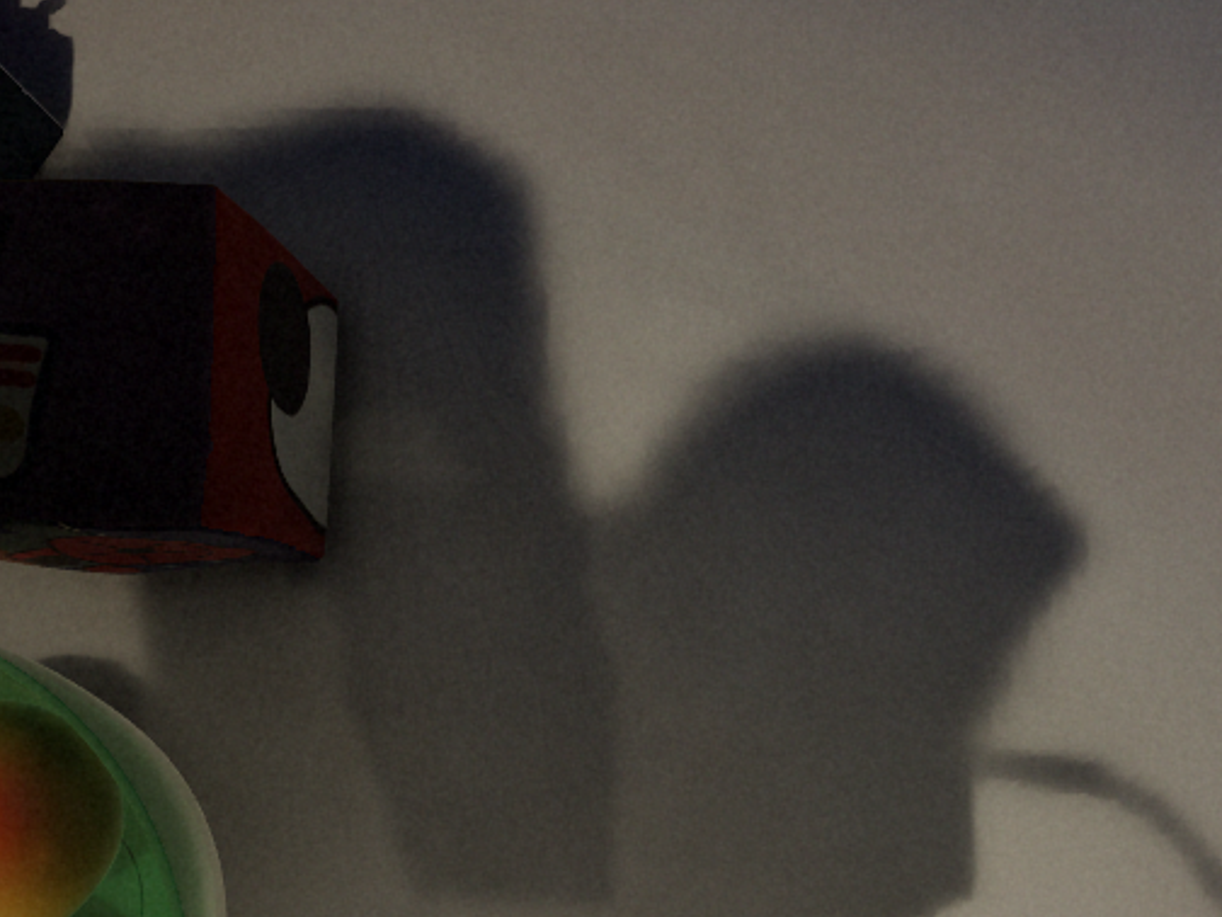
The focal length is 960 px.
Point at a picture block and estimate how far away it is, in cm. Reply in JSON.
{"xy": [144, 343], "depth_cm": 19.7}
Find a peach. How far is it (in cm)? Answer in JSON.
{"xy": [27, 818], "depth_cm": 21.0}
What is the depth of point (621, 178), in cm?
29.1
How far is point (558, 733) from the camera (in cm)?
26.6
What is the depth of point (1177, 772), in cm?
26.6
